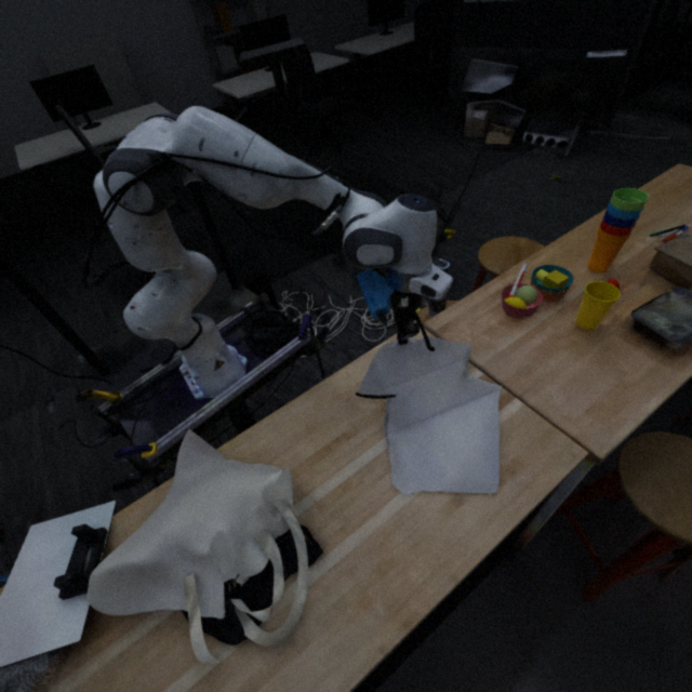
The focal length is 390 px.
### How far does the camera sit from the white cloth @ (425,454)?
~93.4 centimeters

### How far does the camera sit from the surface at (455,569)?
~77.3 centimeters

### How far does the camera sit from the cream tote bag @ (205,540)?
~72.8 centimeters

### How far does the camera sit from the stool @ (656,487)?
~112.8 centimeters

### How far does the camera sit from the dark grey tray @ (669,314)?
~108.3 centimeters

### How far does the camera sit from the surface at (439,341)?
~97.6 centimeters

